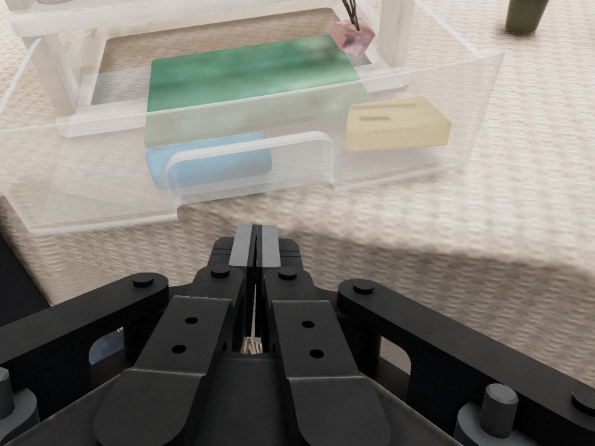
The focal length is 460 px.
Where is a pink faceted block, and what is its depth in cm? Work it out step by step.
Position in the image: (353, 43)
Opposite edges: (332, 37), (363, 20)
Size in the image = √((363 - 332)² + (37 - 20)²) = 35 px
Real size ≈ 2.3 cm
Distance from the camera = focal length · real size / size in the image = 460 · 2.3 / 35 = 30.2 cm
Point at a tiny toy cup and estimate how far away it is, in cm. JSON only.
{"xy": [529, 13], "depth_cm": 30.0}
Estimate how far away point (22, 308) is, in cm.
28.9
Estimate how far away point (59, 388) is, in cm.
9.1
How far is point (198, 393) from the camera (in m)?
0.066
